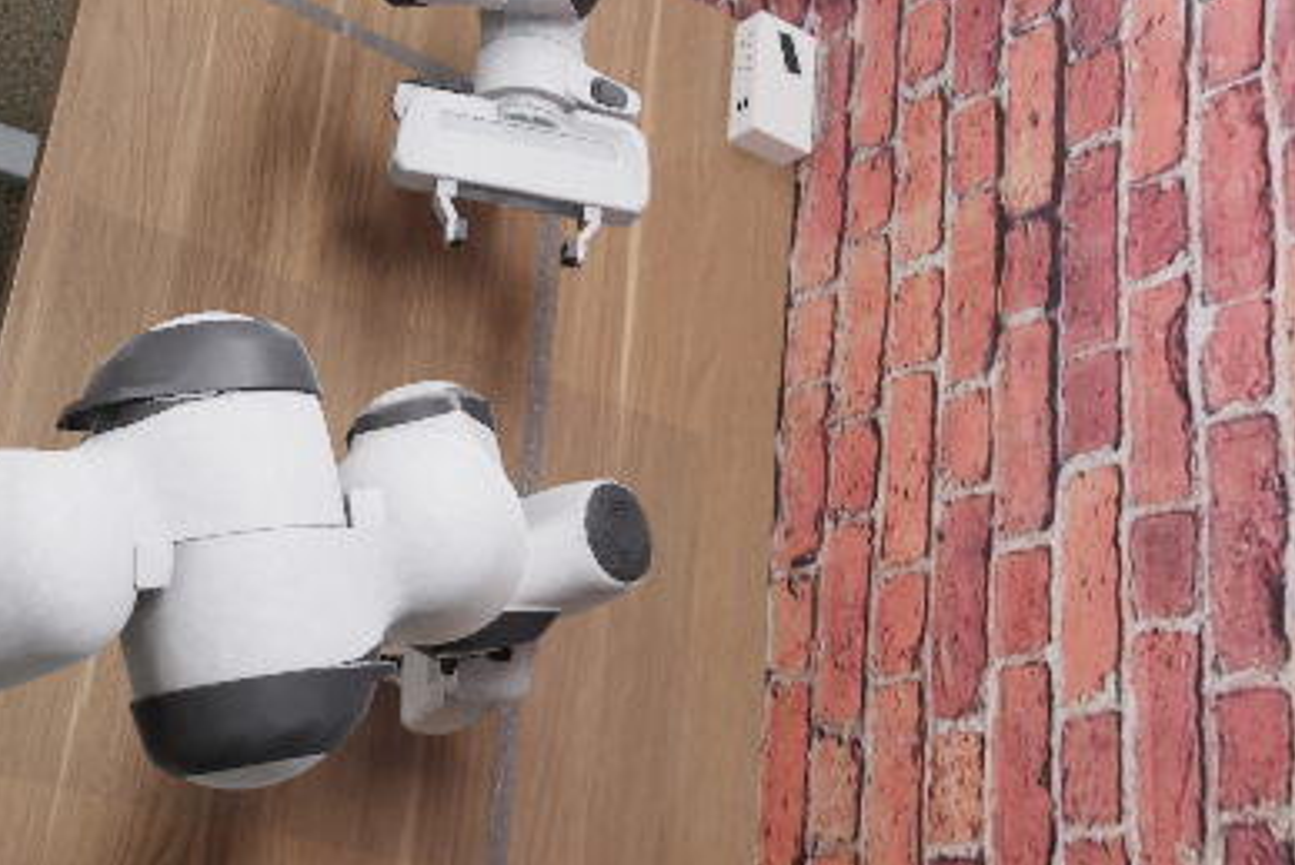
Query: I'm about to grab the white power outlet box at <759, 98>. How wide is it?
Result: 0.09 meters
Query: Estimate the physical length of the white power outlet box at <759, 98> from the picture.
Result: 0.14 meters
